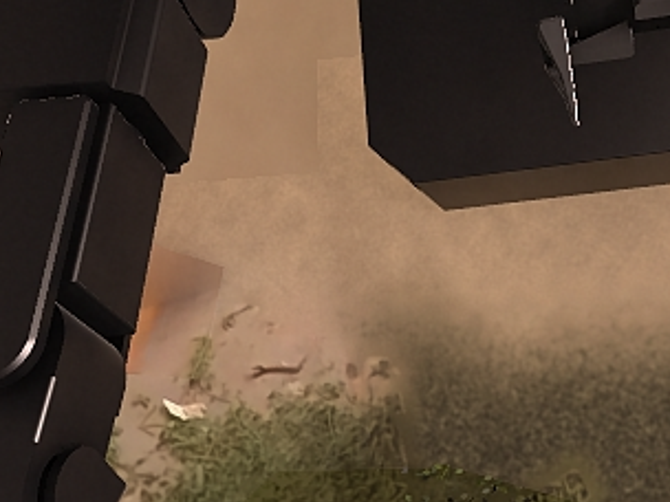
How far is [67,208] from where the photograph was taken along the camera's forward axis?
0.46 metres

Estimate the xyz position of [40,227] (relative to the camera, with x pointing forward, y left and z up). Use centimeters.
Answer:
(45.6, 13.2, 1.0)

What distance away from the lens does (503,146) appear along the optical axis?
50.76 inches

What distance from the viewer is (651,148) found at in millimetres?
1224

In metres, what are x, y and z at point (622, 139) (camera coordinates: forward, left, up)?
(1.238, -0.386, 0.151)

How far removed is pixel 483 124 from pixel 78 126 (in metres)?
0.89

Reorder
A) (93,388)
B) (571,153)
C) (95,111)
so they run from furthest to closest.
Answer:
(571,153), (95,111), (93,388)

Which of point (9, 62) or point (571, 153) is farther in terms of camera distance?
point (571, 153)

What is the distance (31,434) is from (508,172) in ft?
3.16

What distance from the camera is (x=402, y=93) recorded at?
4.421ft

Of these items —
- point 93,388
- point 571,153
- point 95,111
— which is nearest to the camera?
point 93,388

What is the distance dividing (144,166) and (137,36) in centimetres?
6.6

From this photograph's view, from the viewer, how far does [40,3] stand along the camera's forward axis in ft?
1.72

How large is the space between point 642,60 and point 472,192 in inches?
12.25

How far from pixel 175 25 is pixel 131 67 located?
0.05 meters

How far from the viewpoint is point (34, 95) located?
0.50 meters

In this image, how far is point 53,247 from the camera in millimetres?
450

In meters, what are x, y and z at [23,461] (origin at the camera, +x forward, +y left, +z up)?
(0.414, 0.129, -0.089)

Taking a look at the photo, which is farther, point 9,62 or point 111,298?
point 9,62

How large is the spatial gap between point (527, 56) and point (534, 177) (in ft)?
0.55

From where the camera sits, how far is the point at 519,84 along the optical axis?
1295mm

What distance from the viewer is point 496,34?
51.79 inches
